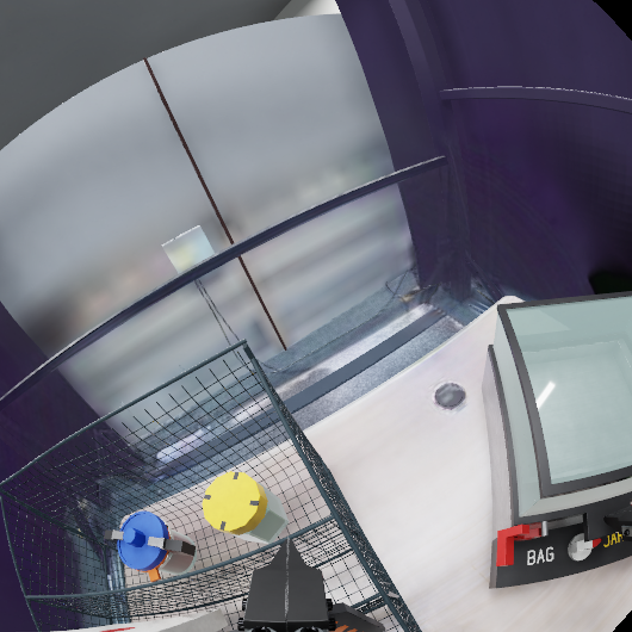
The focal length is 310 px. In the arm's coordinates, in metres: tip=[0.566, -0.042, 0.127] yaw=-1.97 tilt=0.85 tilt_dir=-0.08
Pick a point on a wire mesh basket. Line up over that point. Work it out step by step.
Wire mesh basket: pixel (386, 592)
Where the gripper would land: (360, 570)
Error right in the image ≈ 0.036 m
Error up in the image ≈ -0.031 m
Image right, in the arm's axes = (cos(yaw), sin(yaw)) = (cos(-1.97), sin(-1.97)) = (-0.389, -0.921)
Image up, in the arm's axes = (-sin(yaw), cos(yaw)) = (0.921, -0.389)
Move = error right * image right + error up * image up = 0.036 * (-0.389, -0.921) + (-0.031) * (0.921, -0.389) = (-0.043, -0.021) m
Goal = tip + move = (0.566, -0.042) + (-0.043, -0.021) = (0.523, -0.063) m
Length of the move = sqrt((-0.043)^2 + (-0.021)^2) = 0.048 m
Already lined up (within 0.02 m)? 0.048 >= 0.02, so no
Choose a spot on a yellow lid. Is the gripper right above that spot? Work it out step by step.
Yellow lid: pixel (233, 500)
Where the gripper would land: (360, 570)
Error right in the image ≈ -0.094 m
Error up in the image ≈ 0.063 m
Image right, in the arm's axes = (cos(yaw), sin(yaw)) = (cos(-1.97), sin(-1.97)) = (-0.389, -0.921)
Image up, in the arm's axes = (-sin(yaw), cos(yaw)) = (0.921, -0.389)
Move = error right * image right + error up * image up = -0.094 * (-0.389, -0.921) + 0.063 * (0.921, -0.389) = (0.095, 0.062) m
Goal = tip + move = (0.566, -0.042) + (0.095, 0.062) = (0.661, 0.020) m
Length of the move = sqrt(0.095^2 + 0.062^2) = 0.113 m
Lined up (within 0.02 m)? 0.113 >= 0.02, so no
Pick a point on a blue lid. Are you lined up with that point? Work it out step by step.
Blue lid: pixel (128, 552)
Where the gripper would land: (360, 570)
Error right in the image ≈ -0.223 m
Error up in the image ≈ -0.003 m
Image right, in the arm's axes = (cos(yaw), sin(yaw)) = (cos(-1.97), sin(-1.97)) = (-0.389, -0.921)
Image up, in the arm's axes = (-sin(yaw), cos(yaw)) = (0.921, -0.389)
Move = error right * image right + error up * image up = -0.223 * (-0.389, -0.921) + (-0.003) * (0.921, -0.389) = (0.084, 0.207) m
Goal = tip + move = (0.566, -0.042) + (0.084, 0.207) = (0.650, 0.165) m
Length of the move = sqrt(0.084^2 + 0.207^2) = 0.223 m
Lined up (within 0.02 m)? 0.223 >= 0.02, so no
